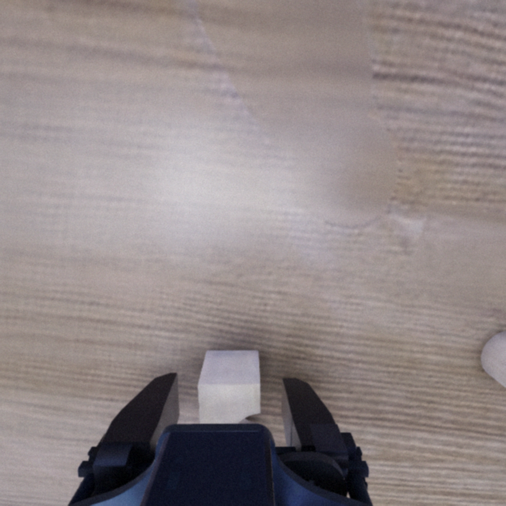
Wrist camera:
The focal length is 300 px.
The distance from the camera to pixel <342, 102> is 139mm.
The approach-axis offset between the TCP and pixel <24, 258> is 16mm.
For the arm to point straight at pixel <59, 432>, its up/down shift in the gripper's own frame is 39mm down.
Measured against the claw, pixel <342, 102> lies right.
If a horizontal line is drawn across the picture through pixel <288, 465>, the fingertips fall above it.
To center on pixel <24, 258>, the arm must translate left.
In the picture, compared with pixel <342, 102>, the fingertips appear lower.
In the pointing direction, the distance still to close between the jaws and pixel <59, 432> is 19mm.
